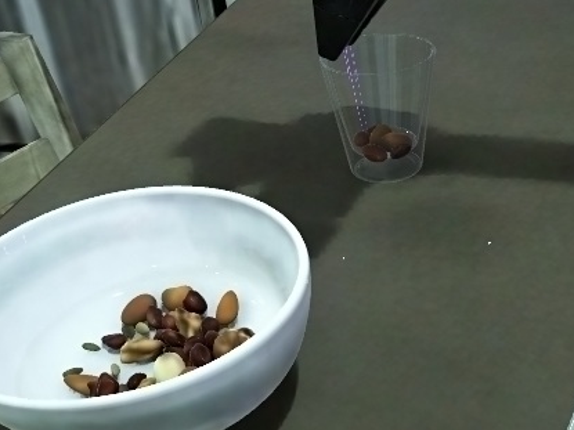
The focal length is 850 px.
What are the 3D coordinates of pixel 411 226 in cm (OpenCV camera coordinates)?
(7.7, 0.7, 52.2)

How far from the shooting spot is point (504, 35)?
2.584 feet

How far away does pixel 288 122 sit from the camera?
67.8 centimetres

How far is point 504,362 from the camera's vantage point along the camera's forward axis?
1.327 ft

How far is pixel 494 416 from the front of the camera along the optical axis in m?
0.38

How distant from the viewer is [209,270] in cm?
45.3

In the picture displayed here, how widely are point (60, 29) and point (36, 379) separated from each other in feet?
2.74

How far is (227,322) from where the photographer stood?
424 millimetres

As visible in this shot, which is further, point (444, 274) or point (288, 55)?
point (288, 55)

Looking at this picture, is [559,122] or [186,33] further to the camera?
[186,33]

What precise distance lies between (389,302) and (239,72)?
386 mm

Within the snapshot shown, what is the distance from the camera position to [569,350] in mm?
405

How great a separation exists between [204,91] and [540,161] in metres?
0.32

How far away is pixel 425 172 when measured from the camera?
1.898 feet

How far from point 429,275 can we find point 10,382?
223 millimetres

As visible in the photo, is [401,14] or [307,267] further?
[401,14]

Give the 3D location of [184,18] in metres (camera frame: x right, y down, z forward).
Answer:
(-0.129, -0.250, 1.096)

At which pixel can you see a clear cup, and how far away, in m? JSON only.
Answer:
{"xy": [385, 82], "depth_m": 0.520}
